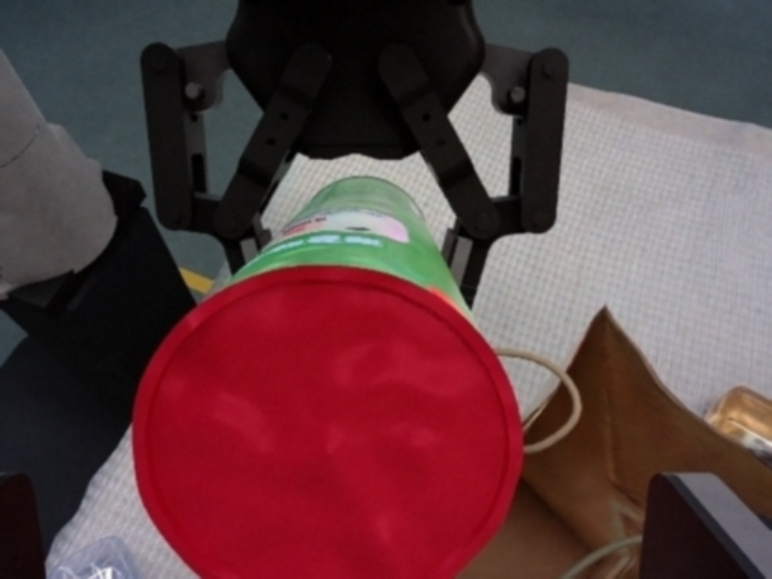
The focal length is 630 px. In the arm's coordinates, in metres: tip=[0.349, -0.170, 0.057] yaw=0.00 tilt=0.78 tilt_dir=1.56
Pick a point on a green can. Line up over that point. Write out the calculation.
Green can: pixel (323, 468)
Going straight down, the gripper lands at: (350, 536)
Error right in the image ~ -0.005 m
Error up in the image ~ 0.009 m
Image right, in the arm's axes = (cos(yaw), sin(yaw)) = (cos(0.00), sin(0.00)) = (1.000, 0.000)
Image up, in the arm's axes = (-sin(yaw), cos(yaw)) = (0.000, 1.000)
Move = error right * image right + error up * image up = -0.005 * (1.000, 0.000) + 0.009 * (0.000, 1.000) = (-0.005, 0.009) m
New position = tip + move = (0.349, -0.170) + (-0.005, 0.009) = (0.344, -0.161) m
Distance to move = sqrt((-0.005)**2 + 0.009**2) = 0.010 m
Lined up before the move (within 0.02 m)? 0.010 < 0.02, so yes
